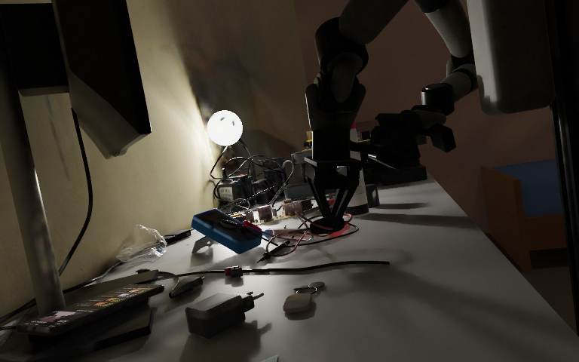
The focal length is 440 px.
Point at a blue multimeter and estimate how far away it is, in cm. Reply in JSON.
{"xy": [240, 242], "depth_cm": 76.0}
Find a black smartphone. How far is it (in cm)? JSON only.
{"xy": [63, 324], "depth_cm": 46.4}
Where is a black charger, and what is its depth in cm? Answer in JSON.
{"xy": [198, 316], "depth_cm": 43.5}
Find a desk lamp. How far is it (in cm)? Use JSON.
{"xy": [222, 134], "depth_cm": 140.9}
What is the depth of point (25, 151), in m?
0.533
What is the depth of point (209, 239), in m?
0.853
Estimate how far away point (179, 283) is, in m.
0.603
